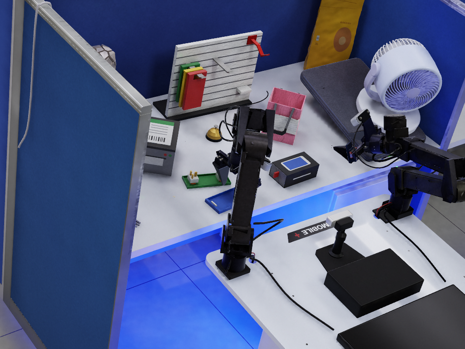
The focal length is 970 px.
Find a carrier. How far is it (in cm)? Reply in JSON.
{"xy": [284, 128], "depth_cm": 295.2}
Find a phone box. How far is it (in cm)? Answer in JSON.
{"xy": [297, 170], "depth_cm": 286.2}
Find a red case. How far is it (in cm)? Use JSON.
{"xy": [191, 90], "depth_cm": 293.1}
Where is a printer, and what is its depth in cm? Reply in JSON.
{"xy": [155, 154], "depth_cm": 276.9}
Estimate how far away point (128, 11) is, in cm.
286.4
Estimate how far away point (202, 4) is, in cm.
302.9
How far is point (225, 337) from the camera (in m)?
3.350
